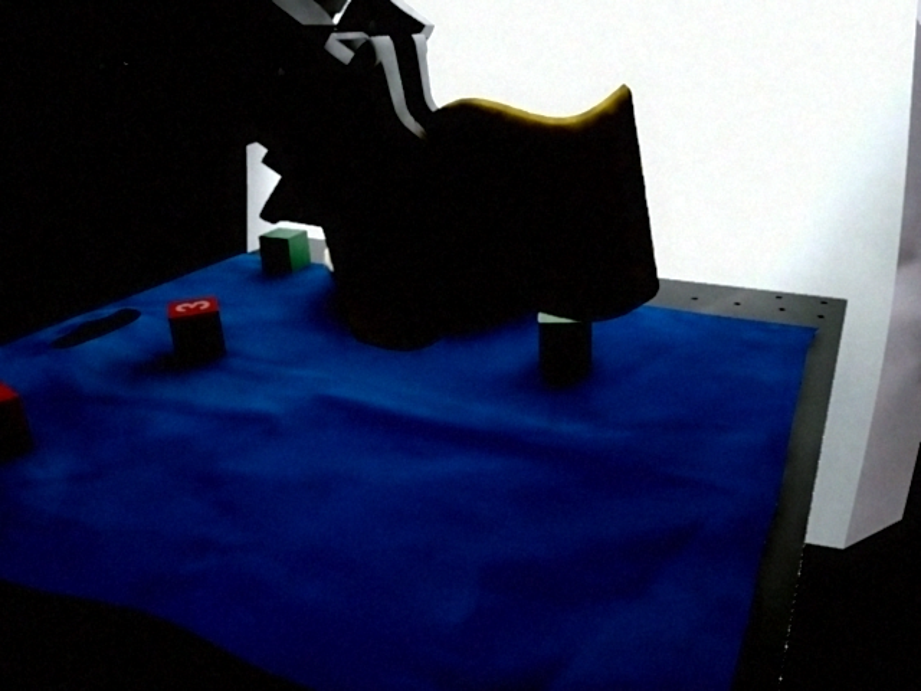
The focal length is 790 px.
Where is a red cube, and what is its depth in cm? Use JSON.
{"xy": [205, 327], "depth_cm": 48.8}
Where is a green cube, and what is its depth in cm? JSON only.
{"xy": [284, 242], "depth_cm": 64.5}
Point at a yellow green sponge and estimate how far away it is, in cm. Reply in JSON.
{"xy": [531, 167], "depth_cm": 23.8}
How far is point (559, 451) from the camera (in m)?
0.377
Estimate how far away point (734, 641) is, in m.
0.262
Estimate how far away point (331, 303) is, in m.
0.585
